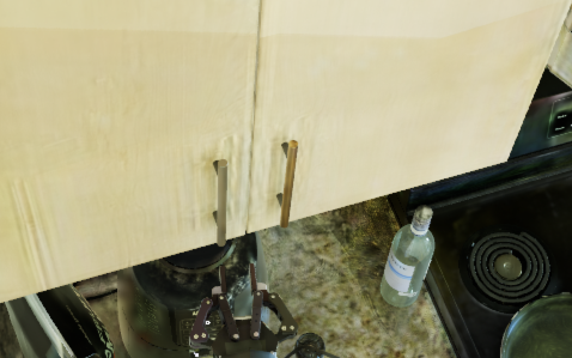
Input: Which sits closer to the camera, the spot at pixel 147,83 or the black pouch at 56,340, in this frame? Answer in a sentence.
Output: Out of the spot at pixel 147,83 and the black pouch at 56,340, closest to the camera is the spot at pixel 147,83.
Input: Is the spot at pixel 419,176 farther from the camera than the clear bottle at 406,253? Reply YES or NO.
Output: NO.
Input: How far from the camera would you say the spot at pixel 292,302 is? Answer in a sentence.
Output: The z-distance from the camera to the spot at pixel 292,302 is 2.32 m.
Input: Report the depth value at the spot at pixel 34,104. Answer in a sentence.
Output: From the viewpoint of this photo, the spot at pixel 34,104 is 1.30 m away.
Input: Compute the depth of the spot at pixel 143,246 in camera coordinates. Answer in a sentence.
Output: The range from the camera to the spot at pixel 143,246 is 1.65 m.
Input: How far away from the viewer does the spot at pixel 132,158 sit? Answer in a sentence.
Output: From the viewpoint of this photo, the spot at pixel 132,158 is 1.46 m away.
